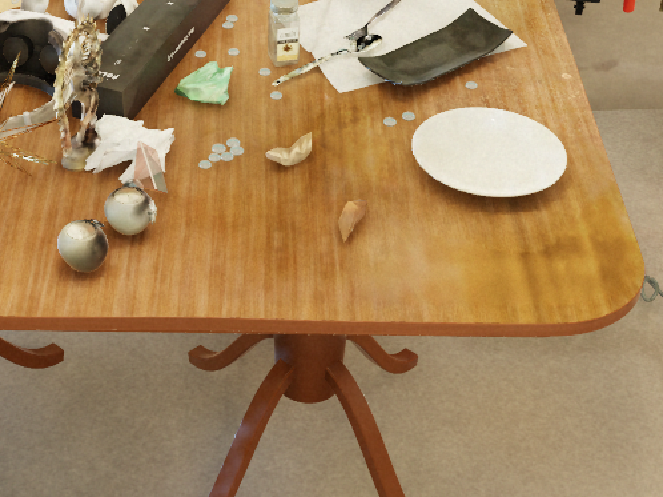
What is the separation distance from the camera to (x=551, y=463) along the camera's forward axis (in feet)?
8.41

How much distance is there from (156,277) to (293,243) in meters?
0.19

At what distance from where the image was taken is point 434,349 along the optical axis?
2788 millimetres

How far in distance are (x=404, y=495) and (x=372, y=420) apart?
0.15 meters

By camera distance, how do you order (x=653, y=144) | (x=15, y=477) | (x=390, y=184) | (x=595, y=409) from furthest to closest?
(x=653, y=144) → (x=595, y=409) → (x=15, y=477) → (x=390, y=184)

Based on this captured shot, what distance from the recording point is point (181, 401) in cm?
263.9

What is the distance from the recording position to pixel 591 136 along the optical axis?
2005 mm

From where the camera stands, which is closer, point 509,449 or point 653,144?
point 509,449

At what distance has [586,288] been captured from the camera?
1730mm

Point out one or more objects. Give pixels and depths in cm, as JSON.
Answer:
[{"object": "white plate", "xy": [461, 136], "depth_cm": 197.0}, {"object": "small round ornament", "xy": [135, 212], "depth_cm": 173.7}, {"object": "silver spoon", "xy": [358, 45], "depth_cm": 217.2}, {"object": "round candle holder", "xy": [88, 253], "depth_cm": 167.7}, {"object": "black tray", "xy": [414, 61], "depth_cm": 213.0}, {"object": "brown ornament", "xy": [80, 147], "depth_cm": 186.9}]

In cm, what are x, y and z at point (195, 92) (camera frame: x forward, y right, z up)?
(202.6, -20.8, 23.7)

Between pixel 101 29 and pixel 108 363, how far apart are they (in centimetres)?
79.4

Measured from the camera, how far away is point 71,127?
1.97 meters

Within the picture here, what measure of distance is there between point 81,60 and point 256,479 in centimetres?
98.7

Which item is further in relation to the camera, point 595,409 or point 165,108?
point 595,409

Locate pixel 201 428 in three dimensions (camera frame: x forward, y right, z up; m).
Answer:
(2.588, -0.252, -0.349)

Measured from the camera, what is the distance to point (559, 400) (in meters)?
2.69

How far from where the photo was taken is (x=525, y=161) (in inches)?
76.07
